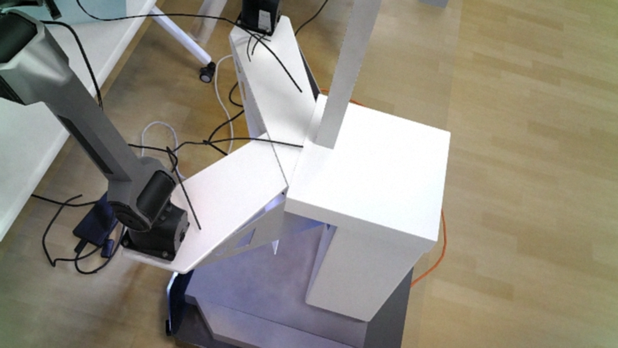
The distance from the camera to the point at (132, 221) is 81 cm.
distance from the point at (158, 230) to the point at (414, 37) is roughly 190 cm
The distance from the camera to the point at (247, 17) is 124 cm.
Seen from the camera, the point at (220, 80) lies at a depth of 215 cm.
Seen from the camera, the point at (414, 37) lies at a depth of 246 cm.
